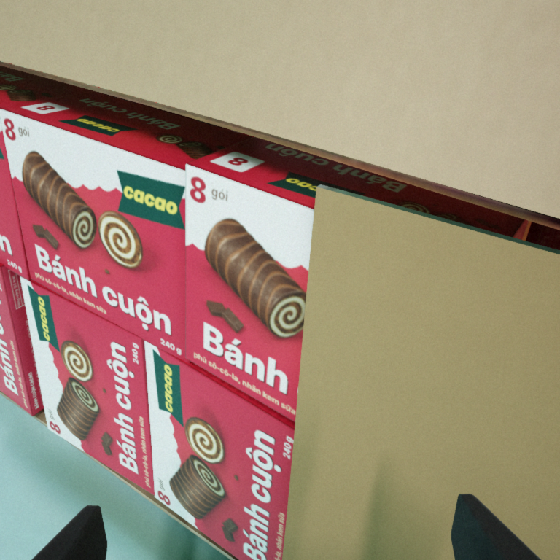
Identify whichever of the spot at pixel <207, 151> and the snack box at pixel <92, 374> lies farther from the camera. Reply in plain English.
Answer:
Out of the spot at pixel <207, 151> and the snack box at pixel <92, 374>, the one further from the camera is the snack box at pixel <92, 374>.
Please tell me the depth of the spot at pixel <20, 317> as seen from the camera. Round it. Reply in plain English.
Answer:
The spot at pixel <20, 317> appears at a camera distance of 37 cm.
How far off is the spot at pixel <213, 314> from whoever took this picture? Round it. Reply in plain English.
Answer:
From the viewpoint of this photo, the spot at pixel <213, 314> is 25 cm away.
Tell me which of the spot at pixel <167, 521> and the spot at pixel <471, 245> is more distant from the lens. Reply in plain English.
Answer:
Between the spot at pixel <167, 521> and the spot at pixel <471, 245>, the one lying at greater depth is the spot at pixel <167, 521>.
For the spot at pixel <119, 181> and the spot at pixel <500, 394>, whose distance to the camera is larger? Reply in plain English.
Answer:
Between the spot at pixel <119, 181> and the spot at pixel <500, 394>, the greater distance from the camera belongs to the spot at pixel <119, 181>.
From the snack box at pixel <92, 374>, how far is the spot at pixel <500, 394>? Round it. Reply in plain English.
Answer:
Between the snack box at pixel <92, 374> and the spot at pixel <500, 394>, the distance is 23 cm.
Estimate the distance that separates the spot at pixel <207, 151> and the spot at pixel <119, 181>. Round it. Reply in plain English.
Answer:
Between the spot at pixel <207, 151> and the spot at pixel <119, 181>, the distance is 4 cm.
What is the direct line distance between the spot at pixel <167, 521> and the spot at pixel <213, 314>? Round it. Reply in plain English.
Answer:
The spot at pixel <167, 521> and the spot at pixel <213, 314> sit about 28 cm from each other.
